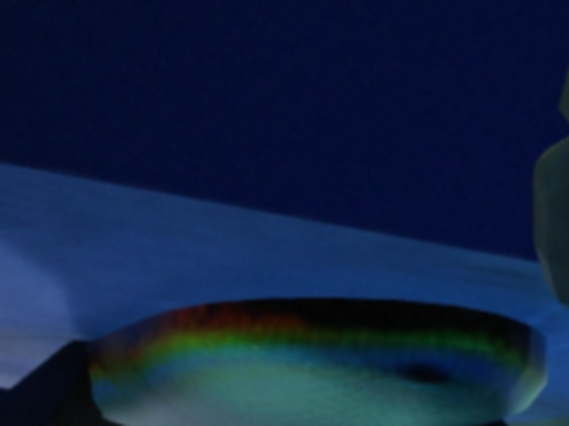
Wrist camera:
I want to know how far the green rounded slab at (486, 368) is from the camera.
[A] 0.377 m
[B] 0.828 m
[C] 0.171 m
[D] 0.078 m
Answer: [D] 0.078 m
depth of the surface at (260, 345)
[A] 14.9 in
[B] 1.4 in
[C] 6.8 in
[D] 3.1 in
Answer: [D] 3.1 in
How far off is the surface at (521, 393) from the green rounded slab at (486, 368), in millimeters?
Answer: 7 mm
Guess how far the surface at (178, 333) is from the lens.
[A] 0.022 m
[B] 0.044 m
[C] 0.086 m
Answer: [C] 0.086 m
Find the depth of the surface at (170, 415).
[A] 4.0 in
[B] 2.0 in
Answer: [A] 4.0 in
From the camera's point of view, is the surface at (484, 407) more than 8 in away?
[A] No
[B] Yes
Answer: [A] No
